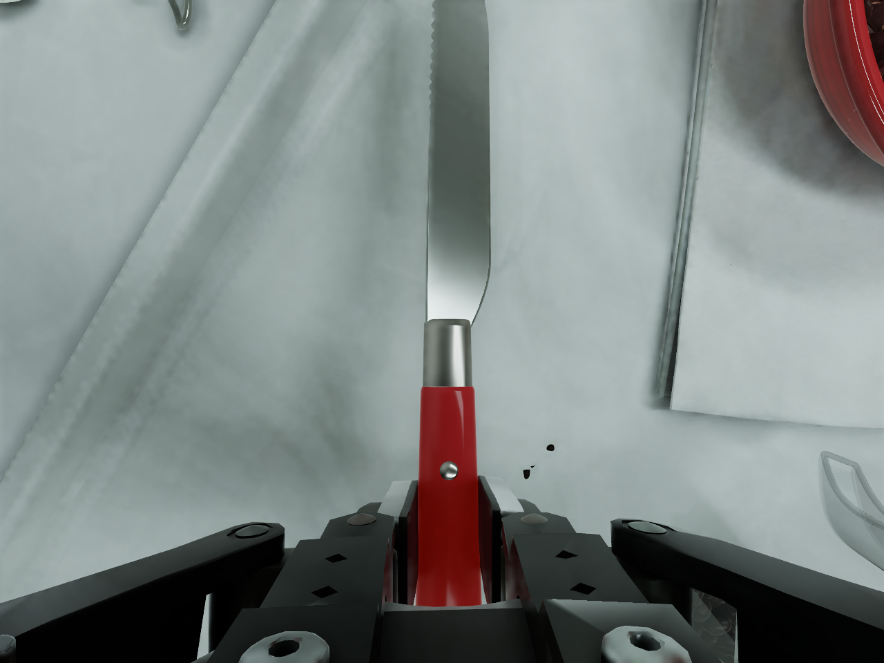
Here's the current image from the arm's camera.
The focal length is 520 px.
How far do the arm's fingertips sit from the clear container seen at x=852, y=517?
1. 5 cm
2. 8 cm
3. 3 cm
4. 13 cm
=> 4.
